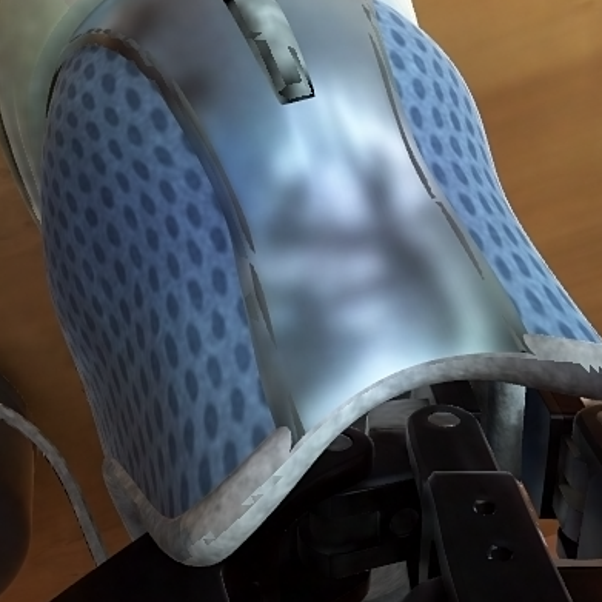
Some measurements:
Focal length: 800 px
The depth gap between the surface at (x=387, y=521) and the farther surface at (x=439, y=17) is 115 millimeters.
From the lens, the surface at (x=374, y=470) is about 122 millimeters away.
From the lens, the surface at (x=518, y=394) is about 135 millimeters away.
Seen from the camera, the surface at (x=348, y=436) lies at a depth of 120 millimeters.
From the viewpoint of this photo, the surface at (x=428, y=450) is 113 millimeters away.
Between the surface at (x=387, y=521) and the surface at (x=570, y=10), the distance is 184 millimeters.
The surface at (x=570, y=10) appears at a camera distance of 241 millimeters.
